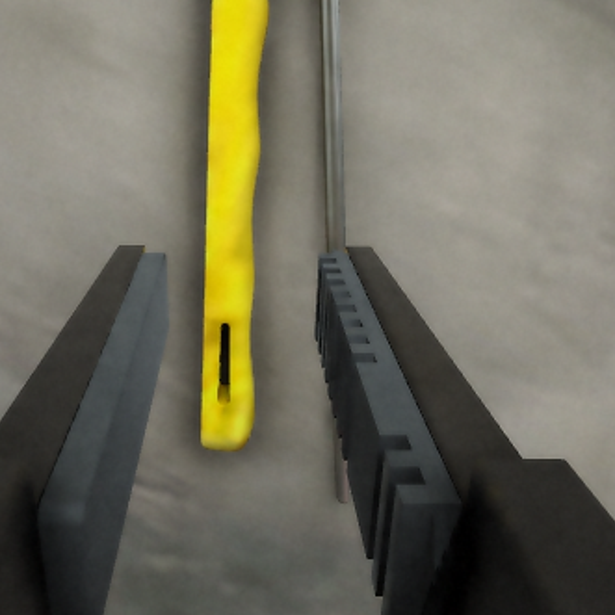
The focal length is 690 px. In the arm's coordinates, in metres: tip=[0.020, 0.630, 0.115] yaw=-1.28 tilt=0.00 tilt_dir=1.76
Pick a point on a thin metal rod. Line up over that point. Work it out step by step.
Thin metal rod: pixel (333, 190)
Spot straight below the gripper: (244, 223)
Error right in the picture ~ 0.017 m
Error up in the picture ~ 0.005 m
Picture right, in the arm's axes = (cos(yaw), sin(yaw)) = (cos(-1.28), sin(-1.28)) = (0.287, -0.958)
Picture up, in the arm's axes = (-sin(yaw), cos(yaw)) = (0.958, 0.287)
Move = error right * picture right + error up * picture up = 0.017 * (0.287, -0.958) + 0.005 * (0.958, 0.287) = (0.010, -0.015) m
Target = tip + move = (0.020, 0.630) + (0.010, -0.015) = (0.030, 0.615) m
Distance to move = sqrt(0.010**2 + (-0.015)**2) = 0.018 m
Lined up before the move (within 0.02 m)? 0.018 < 0.02, so yes
